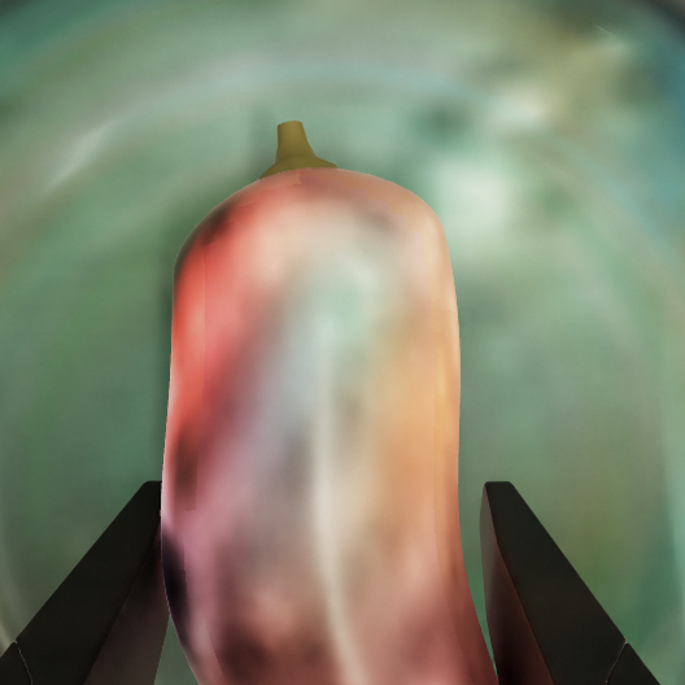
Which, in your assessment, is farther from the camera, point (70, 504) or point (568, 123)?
point (70, 504)

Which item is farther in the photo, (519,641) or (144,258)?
(144,258)

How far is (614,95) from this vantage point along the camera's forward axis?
0.150 m

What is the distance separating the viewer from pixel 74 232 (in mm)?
167

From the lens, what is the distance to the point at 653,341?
0.557ft

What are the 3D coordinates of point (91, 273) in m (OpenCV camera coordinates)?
(-0.046, -0.013, 0.171)

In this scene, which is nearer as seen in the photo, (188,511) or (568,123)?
(188,511)

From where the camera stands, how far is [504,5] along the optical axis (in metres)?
0.144

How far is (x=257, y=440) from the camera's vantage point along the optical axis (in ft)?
0.379

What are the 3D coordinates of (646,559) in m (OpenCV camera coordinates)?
(0.059, 0.042, 0.179)

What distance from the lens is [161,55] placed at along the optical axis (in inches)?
5.98

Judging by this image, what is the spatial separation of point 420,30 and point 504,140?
0.081ft

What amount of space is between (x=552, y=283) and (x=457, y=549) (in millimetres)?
62

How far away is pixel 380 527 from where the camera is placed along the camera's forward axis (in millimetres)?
116

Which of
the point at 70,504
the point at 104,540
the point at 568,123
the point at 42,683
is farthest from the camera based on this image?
the point at 70,504

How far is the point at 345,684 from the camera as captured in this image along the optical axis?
0.114 meters

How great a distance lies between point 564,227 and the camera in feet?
0.547

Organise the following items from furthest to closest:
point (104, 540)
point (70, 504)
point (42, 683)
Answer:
point (70, 504)
point (104, 540)
point (42, 683)

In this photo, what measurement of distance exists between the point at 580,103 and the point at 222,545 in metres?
0.093

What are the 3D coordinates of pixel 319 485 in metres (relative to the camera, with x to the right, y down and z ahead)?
(-0.003, 0.018, 0.114)

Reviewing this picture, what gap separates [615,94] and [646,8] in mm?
17

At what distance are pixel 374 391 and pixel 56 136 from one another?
7.7cm

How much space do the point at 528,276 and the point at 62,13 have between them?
9.1 cm
